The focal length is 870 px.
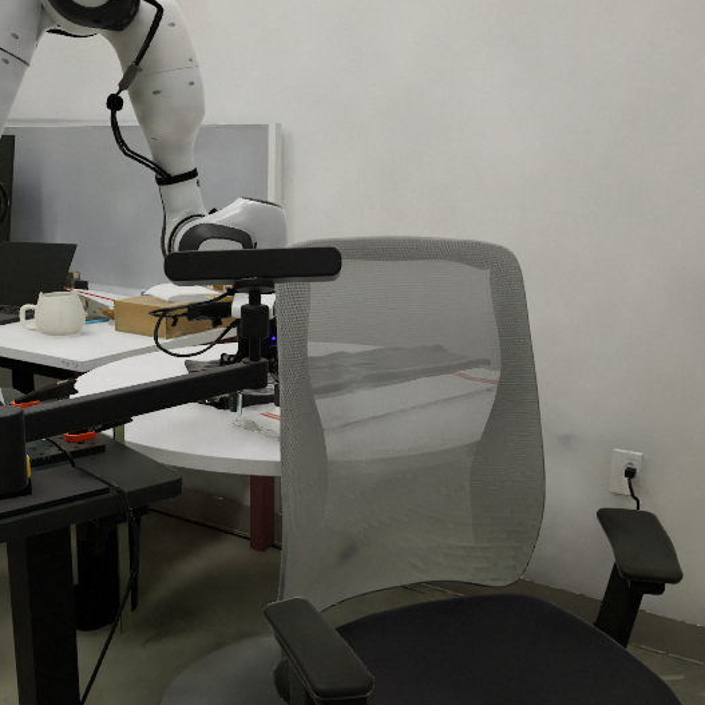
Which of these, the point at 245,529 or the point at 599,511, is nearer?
the point at 599,511

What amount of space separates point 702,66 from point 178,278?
60.19 inches

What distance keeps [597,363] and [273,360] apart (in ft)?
3.389

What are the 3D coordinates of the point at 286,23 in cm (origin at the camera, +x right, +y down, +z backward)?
(-18.1, -91.0, -243.0)

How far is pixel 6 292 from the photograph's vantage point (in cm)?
255.6

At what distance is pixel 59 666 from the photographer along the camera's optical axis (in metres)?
1.372

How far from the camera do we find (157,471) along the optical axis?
1.178 metres

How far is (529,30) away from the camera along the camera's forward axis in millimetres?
2097

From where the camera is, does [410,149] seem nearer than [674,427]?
No

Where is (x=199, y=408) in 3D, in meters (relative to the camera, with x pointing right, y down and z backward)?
(-0.277, 0.102, -1.579)

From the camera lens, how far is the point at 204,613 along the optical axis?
231.4cm

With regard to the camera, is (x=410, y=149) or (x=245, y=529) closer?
(x=410, y=149)

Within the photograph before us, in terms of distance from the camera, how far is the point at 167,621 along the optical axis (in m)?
2.268

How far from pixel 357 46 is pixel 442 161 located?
0.392m

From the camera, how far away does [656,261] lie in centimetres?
203.4

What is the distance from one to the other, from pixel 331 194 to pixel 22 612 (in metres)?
1.462

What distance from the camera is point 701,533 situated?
208.2 centimetres
